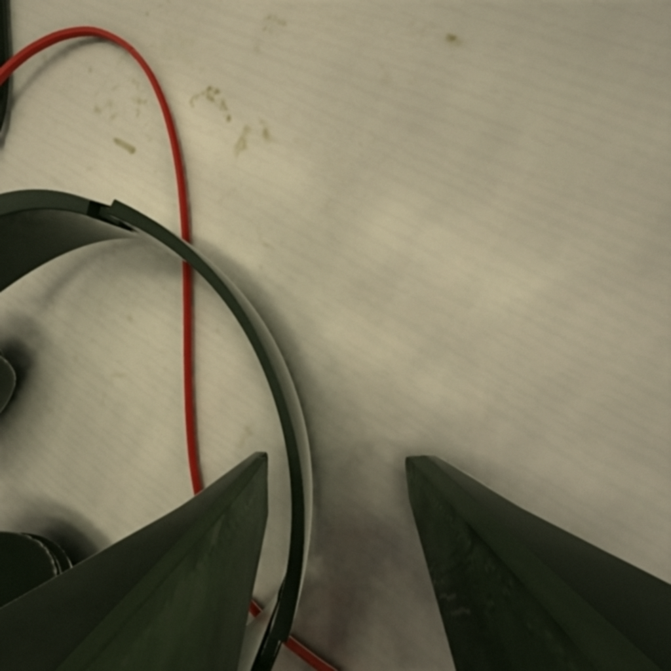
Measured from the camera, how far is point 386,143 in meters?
0.09

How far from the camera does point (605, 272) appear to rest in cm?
7.3

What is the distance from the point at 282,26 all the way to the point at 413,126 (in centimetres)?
6.2

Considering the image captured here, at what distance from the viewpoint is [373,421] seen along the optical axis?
8.6 cm

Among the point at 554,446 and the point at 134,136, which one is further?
the point at 134,136

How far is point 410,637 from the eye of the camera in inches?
3.29

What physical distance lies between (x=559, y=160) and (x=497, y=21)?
47 mm

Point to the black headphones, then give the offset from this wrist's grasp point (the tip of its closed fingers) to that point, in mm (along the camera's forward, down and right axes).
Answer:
[56,228], offset (17, -80, -91)

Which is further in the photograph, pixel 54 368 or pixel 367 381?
pixel 54 368

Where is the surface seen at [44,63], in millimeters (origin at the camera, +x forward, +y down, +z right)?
(113, -118, -127)

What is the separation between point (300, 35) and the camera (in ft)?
0.30

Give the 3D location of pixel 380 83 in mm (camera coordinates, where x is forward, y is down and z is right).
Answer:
(85, -83, 15)

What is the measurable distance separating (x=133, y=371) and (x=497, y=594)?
0.411 feet

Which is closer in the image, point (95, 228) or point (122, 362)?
point (95, 228)

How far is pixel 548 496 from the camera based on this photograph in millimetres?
76

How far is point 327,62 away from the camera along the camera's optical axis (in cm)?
8.9

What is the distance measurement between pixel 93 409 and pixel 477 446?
0.483ft

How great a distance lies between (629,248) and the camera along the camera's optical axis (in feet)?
0.24
